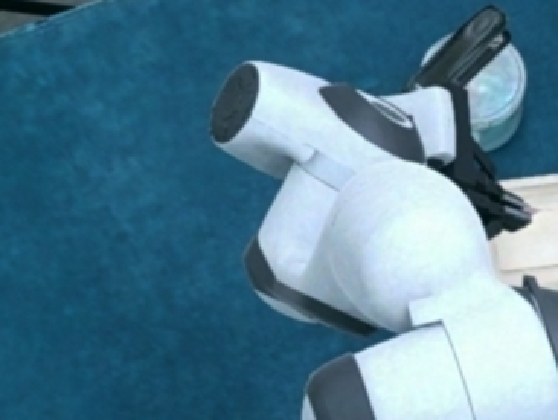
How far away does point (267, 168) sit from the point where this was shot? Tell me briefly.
About 2.43 metres.
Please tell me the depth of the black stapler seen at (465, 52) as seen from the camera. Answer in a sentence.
The depth is 2.73 metres.
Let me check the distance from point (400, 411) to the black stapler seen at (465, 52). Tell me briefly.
Close to 0.80 metres.
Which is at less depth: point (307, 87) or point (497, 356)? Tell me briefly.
Looks like point (497, 356).
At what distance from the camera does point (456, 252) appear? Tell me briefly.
2.04 metres from the camera.
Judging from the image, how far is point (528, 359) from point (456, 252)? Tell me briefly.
Just about 0.09 metres.
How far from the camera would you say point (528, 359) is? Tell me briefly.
1.99 metres or so.
